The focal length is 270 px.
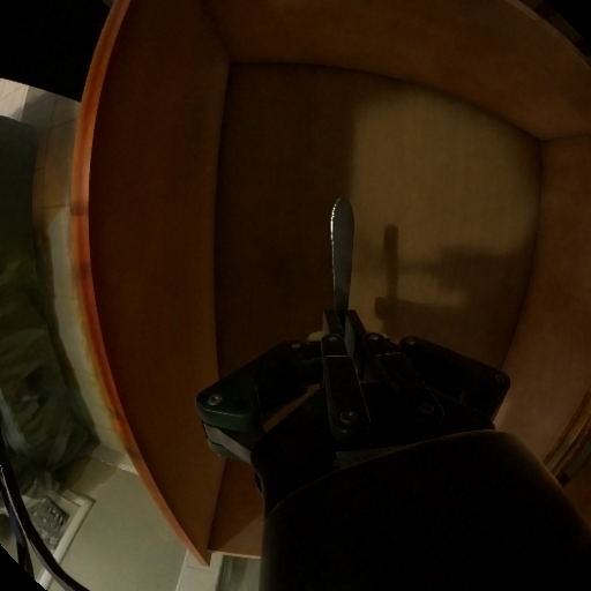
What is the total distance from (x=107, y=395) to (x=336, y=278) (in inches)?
5.42

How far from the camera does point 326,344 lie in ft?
0.393

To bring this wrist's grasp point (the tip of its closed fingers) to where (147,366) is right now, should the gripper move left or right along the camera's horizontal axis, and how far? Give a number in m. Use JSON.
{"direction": "left", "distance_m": 0.106}

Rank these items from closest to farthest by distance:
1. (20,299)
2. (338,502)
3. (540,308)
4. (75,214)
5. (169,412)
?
(338,502) → (75,214) → (169,412) → (540,308) → (20,299)

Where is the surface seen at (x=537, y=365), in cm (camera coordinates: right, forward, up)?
(29.6, 22.2, -8.5)

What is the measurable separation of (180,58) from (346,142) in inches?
6.19

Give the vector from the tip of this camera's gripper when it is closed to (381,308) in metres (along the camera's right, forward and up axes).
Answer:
(0.058, 0.086, 0.005)

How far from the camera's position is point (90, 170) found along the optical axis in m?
0.065

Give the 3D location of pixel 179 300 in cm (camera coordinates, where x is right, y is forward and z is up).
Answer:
(-7.7, 16.4, -0.3)

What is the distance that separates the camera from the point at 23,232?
0.564 m

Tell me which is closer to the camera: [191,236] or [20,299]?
[191,236]

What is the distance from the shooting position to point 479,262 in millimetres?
243

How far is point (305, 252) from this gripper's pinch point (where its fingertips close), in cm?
9.1

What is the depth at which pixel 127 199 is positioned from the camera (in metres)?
0.092

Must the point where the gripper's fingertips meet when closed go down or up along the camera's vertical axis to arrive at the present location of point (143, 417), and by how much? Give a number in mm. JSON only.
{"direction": "down", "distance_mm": 45}

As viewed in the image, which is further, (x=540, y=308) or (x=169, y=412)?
(x=540, y=308)

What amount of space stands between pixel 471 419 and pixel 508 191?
285mm

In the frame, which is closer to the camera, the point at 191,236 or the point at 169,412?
the point at 169,412

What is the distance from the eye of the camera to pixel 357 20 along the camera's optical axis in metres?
0.111

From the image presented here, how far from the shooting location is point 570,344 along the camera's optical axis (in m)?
0.174

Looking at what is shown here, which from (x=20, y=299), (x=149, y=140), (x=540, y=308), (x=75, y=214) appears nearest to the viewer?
(x=75, y=214)

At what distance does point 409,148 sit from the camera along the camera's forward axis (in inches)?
8.25

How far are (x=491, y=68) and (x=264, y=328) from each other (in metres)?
0.325

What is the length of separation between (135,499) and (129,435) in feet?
3.788

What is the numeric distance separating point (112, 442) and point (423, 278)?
138.3cm

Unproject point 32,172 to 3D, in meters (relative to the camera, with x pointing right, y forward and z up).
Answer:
(-0.945, 0.544, 0.442)

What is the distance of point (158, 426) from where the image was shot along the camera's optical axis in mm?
128
